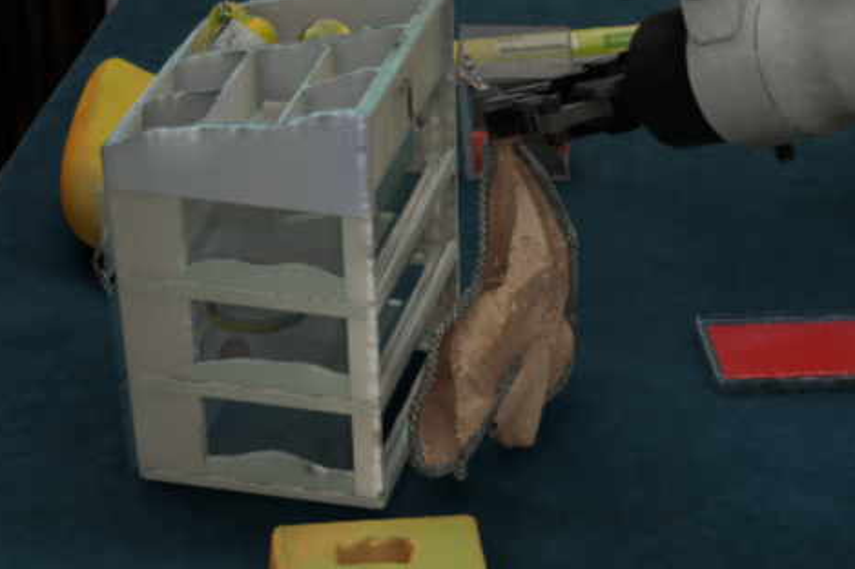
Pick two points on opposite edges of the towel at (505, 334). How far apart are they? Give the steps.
True size: about 16.0 cm
Edges: (475, 450), (547, 175)
Apparent size = sqrt((547 - 475)^2 + (450 - 175)^2) = 284 px
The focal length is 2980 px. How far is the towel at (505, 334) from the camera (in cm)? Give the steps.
Distance = focal length * true size / apparent size = 2980 * 16.0 / 284 = 167.9 cm
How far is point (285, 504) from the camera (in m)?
1.682
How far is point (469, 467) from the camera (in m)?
1.725
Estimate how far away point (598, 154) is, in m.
2.151
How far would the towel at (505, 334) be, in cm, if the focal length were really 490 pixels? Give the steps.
Distance = focal length * true size / apparent size = 490 * 16.0 / 284 = 27.6 cm
